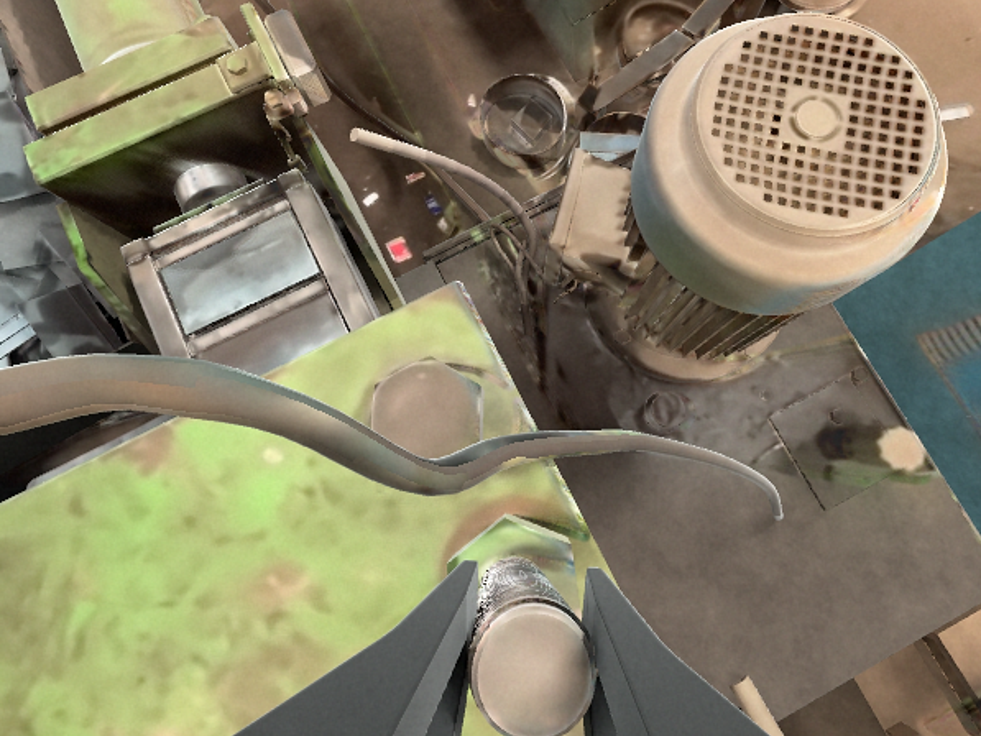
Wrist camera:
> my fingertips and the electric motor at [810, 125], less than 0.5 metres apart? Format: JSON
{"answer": true}
